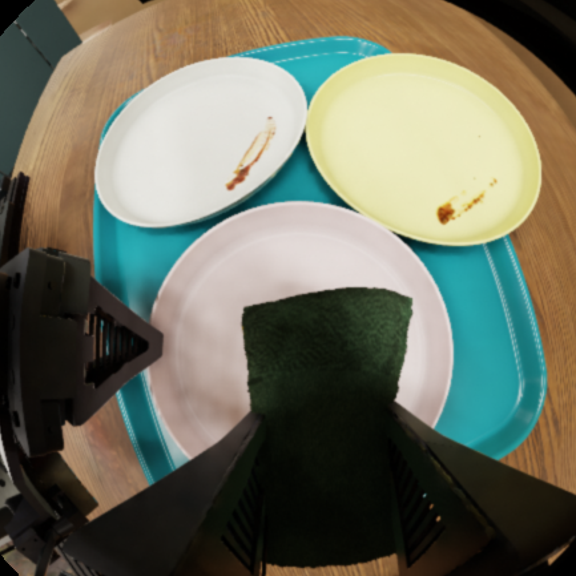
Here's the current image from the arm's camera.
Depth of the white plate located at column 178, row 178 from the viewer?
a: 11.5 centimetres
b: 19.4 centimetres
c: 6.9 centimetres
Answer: b
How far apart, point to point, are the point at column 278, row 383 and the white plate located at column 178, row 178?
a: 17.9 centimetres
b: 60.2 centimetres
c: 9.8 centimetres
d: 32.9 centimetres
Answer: a
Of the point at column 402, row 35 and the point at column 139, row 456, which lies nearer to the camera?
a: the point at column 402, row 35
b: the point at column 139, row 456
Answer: b
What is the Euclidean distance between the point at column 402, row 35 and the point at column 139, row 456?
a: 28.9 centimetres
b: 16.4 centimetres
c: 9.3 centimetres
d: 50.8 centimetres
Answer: d
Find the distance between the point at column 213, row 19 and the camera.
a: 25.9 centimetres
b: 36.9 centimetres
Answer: a
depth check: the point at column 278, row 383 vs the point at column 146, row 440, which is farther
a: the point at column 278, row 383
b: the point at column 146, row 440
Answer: b
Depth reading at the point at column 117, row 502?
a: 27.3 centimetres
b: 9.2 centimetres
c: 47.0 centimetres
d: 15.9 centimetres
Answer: d
